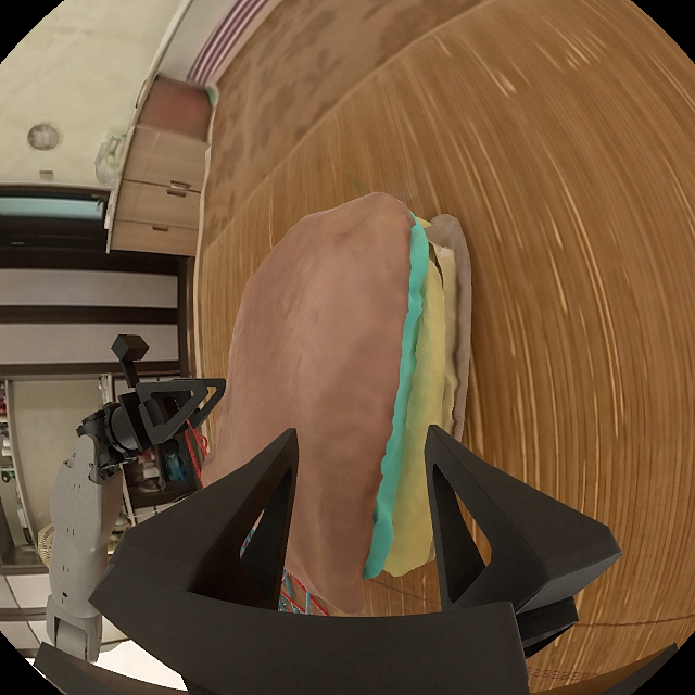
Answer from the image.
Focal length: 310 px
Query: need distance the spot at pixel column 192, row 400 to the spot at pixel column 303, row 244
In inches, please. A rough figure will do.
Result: About 8in, straight-line.
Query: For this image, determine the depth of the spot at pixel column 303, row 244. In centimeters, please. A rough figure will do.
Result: 21cm from the camera.
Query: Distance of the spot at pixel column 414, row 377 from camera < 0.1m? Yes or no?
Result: No
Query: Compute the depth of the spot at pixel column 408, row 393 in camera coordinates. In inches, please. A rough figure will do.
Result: It's about 8in away.
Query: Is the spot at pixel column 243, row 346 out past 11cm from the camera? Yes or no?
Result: Yes
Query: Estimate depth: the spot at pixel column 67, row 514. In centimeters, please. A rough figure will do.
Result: About 25cm from the camera.
